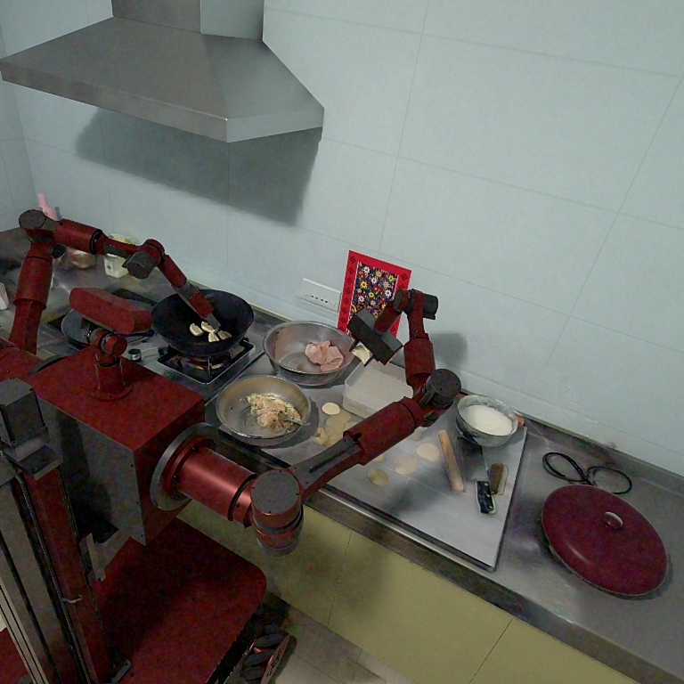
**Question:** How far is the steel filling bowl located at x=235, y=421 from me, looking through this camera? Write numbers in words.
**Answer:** one hundred thirty-six centimetres

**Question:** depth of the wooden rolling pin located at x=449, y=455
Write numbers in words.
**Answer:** one hundred thirty-four centimetres

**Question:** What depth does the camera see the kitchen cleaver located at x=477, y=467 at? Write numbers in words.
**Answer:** one hundred thirty-six centimetres

